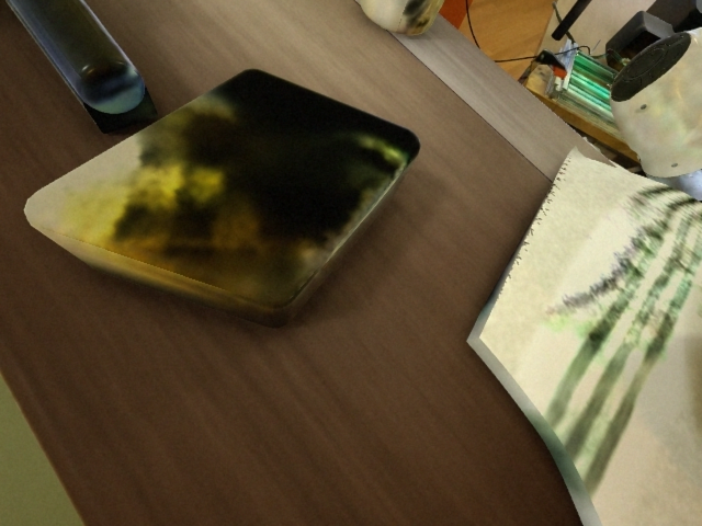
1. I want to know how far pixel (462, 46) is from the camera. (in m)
About 0.244 meters
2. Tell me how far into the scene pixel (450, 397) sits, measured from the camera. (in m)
About 0.130 meters
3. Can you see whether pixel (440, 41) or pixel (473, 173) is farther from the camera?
Pixel (440, 41)
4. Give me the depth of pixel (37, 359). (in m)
About 0.104 meters
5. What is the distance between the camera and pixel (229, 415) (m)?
About 0.110 meters
